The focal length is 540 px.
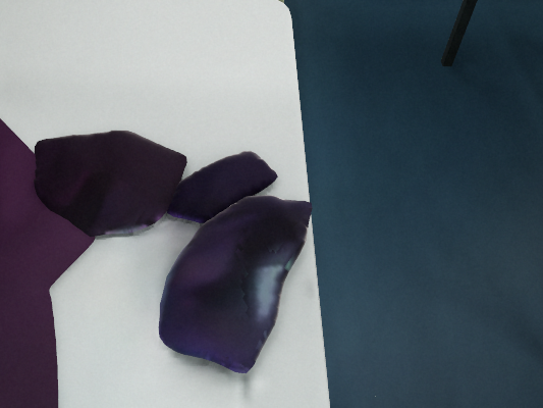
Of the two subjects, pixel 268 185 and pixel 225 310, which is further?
pixel 268 185

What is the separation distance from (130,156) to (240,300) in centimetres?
25.1

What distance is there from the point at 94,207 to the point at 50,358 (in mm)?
180

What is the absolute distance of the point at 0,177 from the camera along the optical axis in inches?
25.72

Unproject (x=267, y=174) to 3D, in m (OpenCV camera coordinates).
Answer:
(-0.005, -0.036, 0.683)

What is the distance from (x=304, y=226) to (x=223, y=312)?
0.15 meters

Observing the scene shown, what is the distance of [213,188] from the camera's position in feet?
2.14

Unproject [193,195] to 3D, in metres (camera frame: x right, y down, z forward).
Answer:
(-0.094, -0.010, 0.650)

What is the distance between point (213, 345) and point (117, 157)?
0.930 feet

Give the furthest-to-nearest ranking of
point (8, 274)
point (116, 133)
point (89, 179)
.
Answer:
point (116, 133) > point (89, 179) > point (8, 274)

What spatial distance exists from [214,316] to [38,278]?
193 millimetres

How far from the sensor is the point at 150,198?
0.65m

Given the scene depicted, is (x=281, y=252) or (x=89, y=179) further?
(x=89, y=179)

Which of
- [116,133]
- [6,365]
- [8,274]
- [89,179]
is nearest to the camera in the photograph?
[6,365]

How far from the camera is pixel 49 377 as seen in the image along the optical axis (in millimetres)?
511

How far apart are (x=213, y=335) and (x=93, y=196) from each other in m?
0.23

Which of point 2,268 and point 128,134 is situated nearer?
point 2,268

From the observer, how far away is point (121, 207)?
2.074ft

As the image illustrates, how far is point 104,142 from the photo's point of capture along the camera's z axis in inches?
27.68

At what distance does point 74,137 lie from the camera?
71.0cm

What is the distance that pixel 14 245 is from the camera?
0.59 metres

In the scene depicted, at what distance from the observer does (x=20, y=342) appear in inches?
20.86

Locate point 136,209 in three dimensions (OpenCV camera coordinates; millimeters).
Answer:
(-157, 7, 634)
